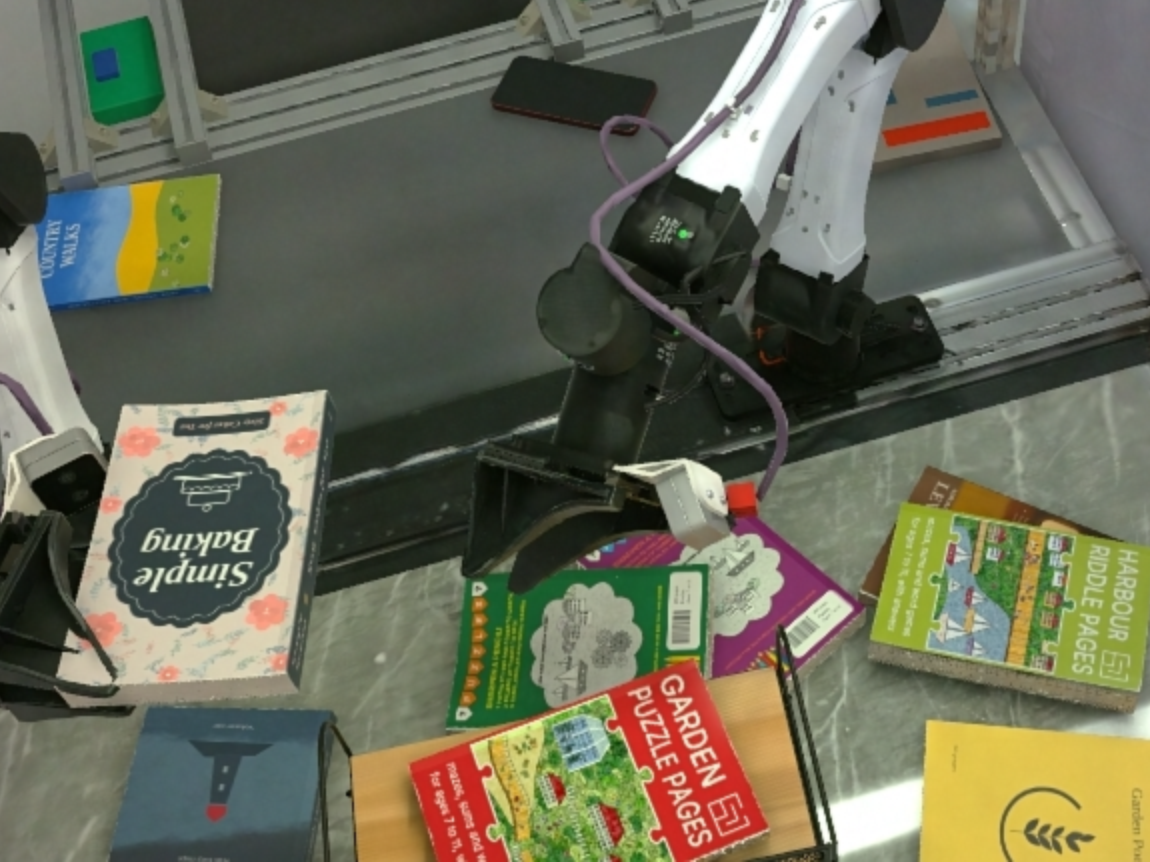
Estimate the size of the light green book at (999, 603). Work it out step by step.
Real size ~ 19.9 cm
Opposite edges: (882, 582), (1147, 631)
Apparent size = sqrt((1147 - 882)**2 + (631 - 582)**2) = 269 px
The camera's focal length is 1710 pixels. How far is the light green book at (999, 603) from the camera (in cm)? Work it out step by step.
Depth = focal length * real size / apparent size = 1710 * 19.9 / 269 = 126.5 cm
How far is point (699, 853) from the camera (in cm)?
104.7
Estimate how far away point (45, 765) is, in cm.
132.8
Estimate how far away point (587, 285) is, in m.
1.041
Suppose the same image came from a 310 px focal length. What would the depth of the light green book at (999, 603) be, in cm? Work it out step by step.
Depth = focal length * real size / apparent size = 310 * 19.9 / 269 = 22.9 cm
